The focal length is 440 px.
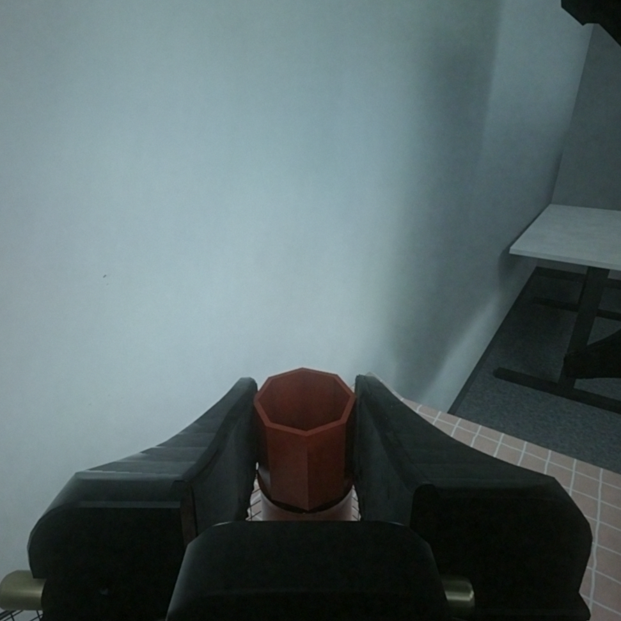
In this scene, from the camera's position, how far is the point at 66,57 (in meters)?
0.319

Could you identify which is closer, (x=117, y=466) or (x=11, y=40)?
(x=117, y=466)

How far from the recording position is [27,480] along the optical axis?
1.210 ft

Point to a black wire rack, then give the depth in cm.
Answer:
(7,613), 26.8 cm

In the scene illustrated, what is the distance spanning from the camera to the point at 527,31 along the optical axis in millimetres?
1545

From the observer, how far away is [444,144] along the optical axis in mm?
1074

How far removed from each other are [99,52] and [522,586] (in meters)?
0.412

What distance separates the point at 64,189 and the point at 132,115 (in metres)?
0.089

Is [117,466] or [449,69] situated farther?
[449,69]

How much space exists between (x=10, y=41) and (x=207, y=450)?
34.5cm

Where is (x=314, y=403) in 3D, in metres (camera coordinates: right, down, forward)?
(0.001, 0.026, 0.122)

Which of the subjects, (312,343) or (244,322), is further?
(312,343)

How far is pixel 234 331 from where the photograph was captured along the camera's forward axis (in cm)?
55.8

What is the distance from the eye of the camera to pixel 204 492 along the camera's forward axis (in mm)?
64

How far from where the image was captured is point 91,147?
1.148ft

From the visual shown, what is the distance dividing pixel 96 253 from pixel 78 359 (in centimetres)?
9.4

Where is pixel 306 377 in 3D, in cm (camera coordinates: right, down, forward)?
(-0.1, 1.8, 11.8)

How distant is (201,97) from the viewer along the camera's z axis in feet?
1.410
